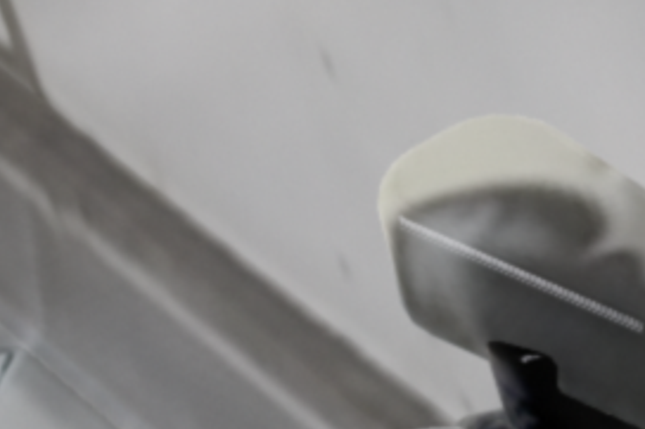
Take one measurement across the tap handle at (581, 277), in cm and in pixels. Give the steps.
Real size ≈ 2.0 cm
Edge pixels: (534, 350), (641, 185)
Size in the image = √((641 - 534)² + (350 - 185)²) = 197 px
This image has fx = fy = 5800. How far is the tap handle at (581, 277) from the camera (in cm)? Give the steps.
Depth = focal length × real size / size in the image = 5800 × 2.0 / 197 = 58.9 cm
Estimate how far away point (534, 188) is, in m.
0.550
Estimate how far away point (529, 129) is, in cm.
55.8
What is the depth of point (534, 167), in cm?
55.3
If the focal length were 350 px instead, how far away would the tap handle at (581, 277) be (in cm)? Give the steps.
Depth = focal length × real size / size in the image = 350 × 2.0 / 197 = 3.6 cm
